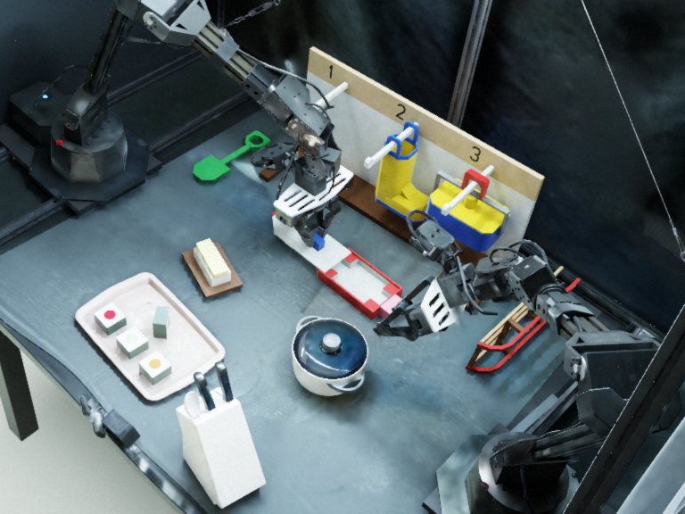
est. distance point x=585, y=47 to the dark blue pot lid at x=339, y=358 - 0.58 metres.
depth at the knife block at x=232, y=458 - 1.32 metres.
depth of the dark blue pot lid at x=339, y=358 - 1.46 metres.
